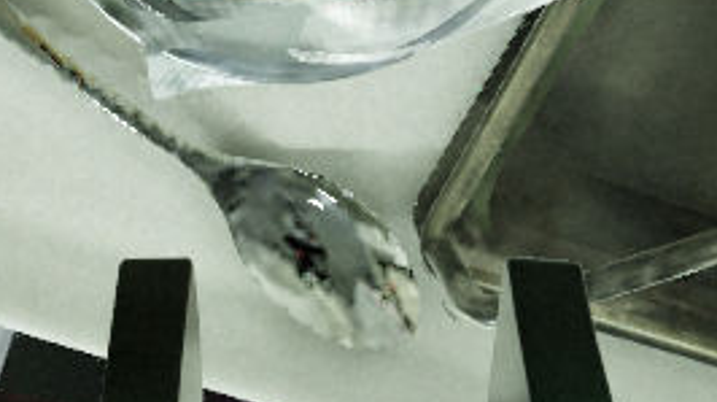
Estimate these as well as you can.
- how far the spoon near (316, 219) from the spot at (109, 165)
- 0.050 meters.
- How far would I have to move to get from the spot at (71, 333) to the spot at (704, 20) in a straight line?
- 0.167 meters.
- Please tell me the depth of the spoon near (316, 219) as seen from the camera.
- 0.350 meters.
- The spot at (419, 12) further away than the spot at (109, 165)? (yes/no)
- No.
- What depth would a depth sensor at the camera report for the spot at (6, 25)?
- 0.308 meters.
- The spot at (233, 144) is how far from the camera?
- 0.338 meters.
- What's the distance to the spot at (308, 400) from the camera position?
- 0.370 meters.
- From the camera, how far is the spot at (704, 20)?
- 0.351 meters.
